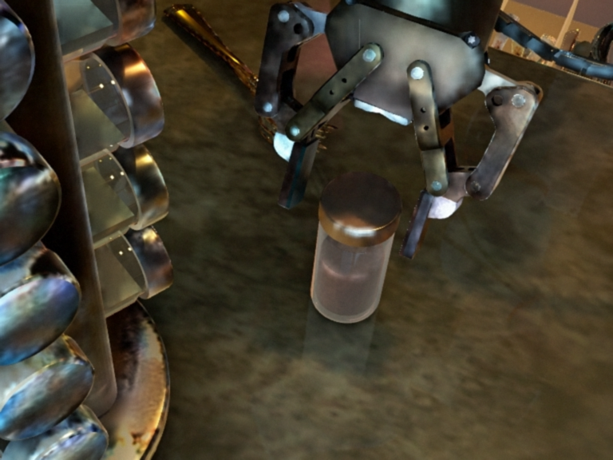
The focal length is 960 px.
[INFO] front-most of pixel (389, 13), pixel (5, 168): Pixel (5, 168).
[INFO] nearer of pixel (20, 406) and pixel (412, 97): Pixel (20, 406).
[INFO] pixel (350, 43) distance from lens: 18.8 in.
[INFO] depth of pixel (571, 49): 37.3 in.
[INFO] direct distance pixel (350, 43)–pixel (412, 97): 1.7 in.
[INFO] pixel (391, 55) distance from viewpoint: 18.6 in.
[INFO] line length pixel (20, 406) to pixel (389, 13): 9.8 in.
